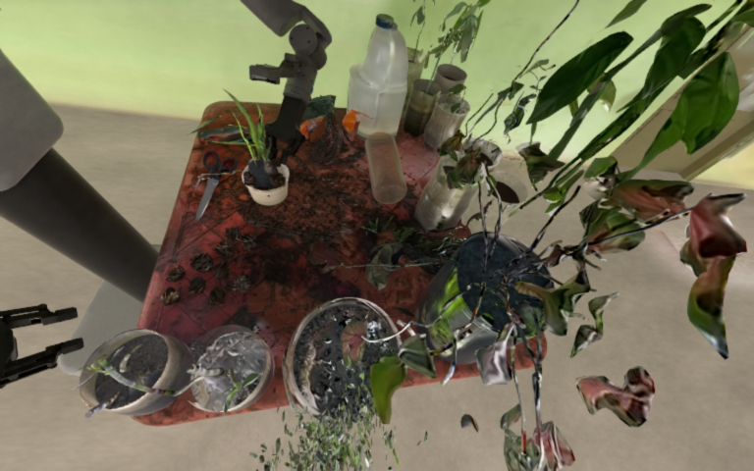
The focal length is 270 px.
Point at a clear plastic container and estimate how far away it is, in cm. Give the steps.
Position in the image: (376, 144)
Edges: (375, 132), (393, 203)
Size in pixels = sqrt((393 - 375)^2 + (203 - 132)^2) = 73 px
Actual size: about 20.3 cm
Depth = focal length * actual size / size in pixels = 270 * 20.3 / 73 = 75.1 cm
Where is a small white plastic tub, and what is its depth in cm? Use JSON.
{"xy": [256, 193], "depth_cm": 61.3}
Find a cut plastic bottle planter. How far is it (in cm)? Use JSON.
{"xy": [215, 360], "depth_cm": 40.5}
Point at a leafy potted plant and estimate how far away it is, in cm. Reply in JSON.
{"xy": [670, 63], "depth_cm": 26.7}
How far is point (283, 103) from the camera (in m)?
0.609
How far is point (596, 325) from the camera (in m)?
0.279
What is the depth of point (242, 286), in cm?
52.5
